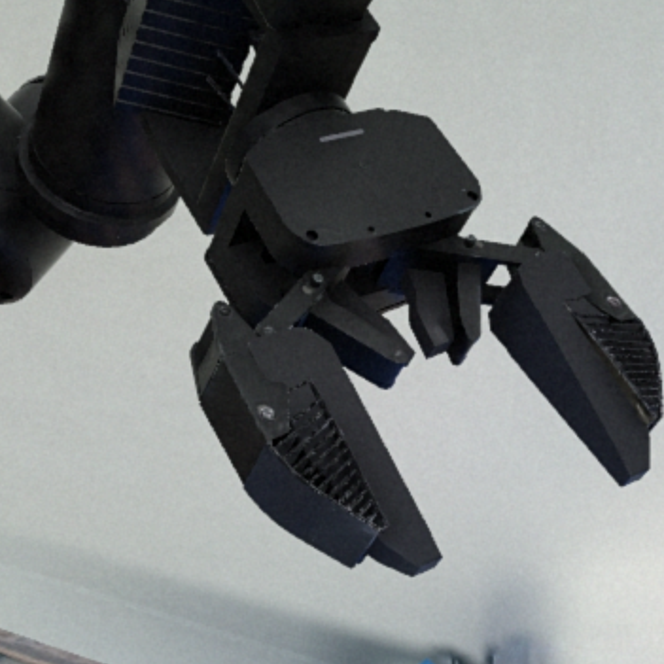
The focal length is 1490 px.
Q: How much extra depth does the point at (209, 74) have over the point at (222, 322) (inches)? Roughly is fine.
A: Roughly 4 in.
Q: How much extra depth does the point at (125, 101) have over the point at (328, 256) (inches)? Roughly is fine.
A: Roughly 4 in.
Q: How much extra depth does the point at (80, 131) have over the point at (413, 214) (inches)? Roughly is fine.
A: Roughly 8 in.
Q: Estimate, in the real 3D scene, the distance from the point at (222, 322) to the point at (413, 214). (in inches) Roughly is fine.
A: It comes to 3 in.
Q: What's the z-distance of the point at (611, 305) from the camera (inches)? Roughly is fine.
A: It's 21 in away.
